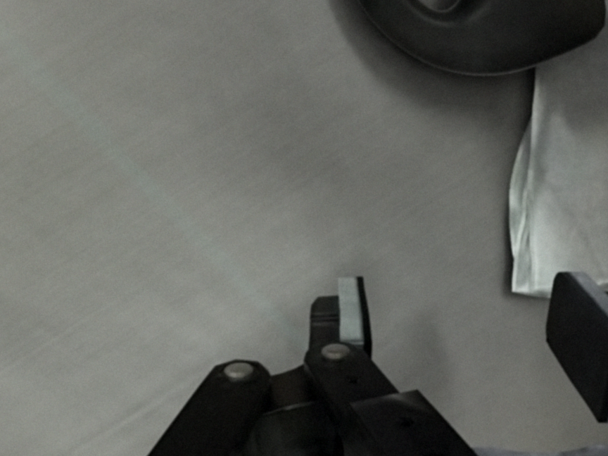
pixel column 209, row 182 depth estimate	0.174 m.
lateral move to align with pixel column 209, row 182	Left 0.066 m.
Image-frame vertical shift to point the fingers at pixel column 209, row 182	Up.
